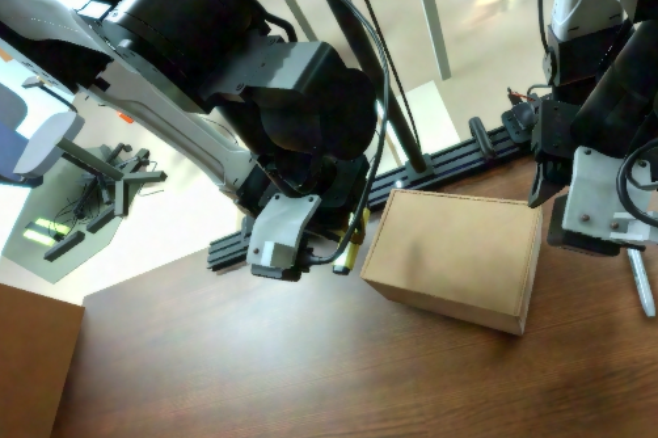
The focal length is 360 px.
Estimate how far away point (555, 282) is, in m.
0.46
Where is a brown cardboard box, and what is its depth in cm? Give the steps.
Position in the image: (480, 247)
Edge pixels: (375, 234), (535, 271)
Span in the image = sqrt((535 - 375)^2 + (271 - 234)^2) = 164 px
True span ≈ 19.9 cm
Depth = focal length * true span / span in the image = 360 * 19.9 / 164 = 43.7 cm
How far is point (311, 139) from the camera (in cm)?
22.2
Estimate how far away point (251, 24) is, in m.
0.25
